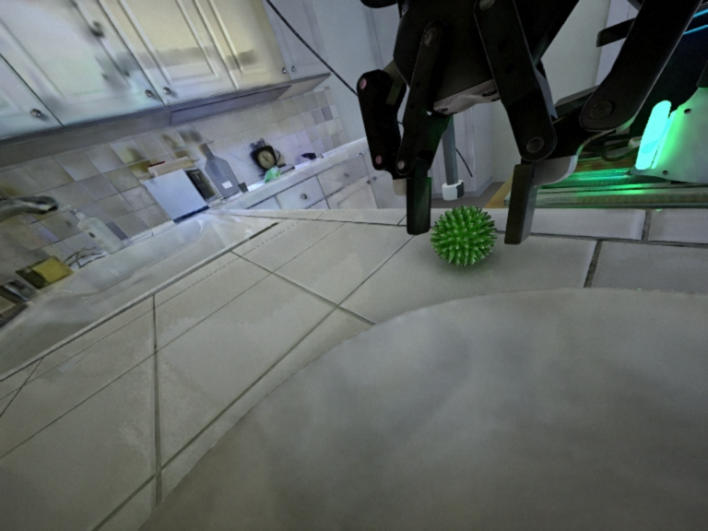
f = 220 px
Question: Along the viewing direction, how far away is the green spiky ball at (469, 236)? Tell me briefly.
Answer: The camera sees the green spiky ball at (469, 236) at a depth of 12.5 cm.

Question: What's the range from the camera to the cupboard door at (245, 45)? Tell me briefly.
Answer: The estimated depth of the cupboard door at (245, 45) from the camera is 124.6 cm.

Question: Judging from the image, how far is the drawer at (300, 195) from the cupboard door at (245, 45)? Tell me briefly.
Answer: The Euclidean distance from the drawer at (300, 195) to the cupboard door at (245, 45) measures 88.0 cm.

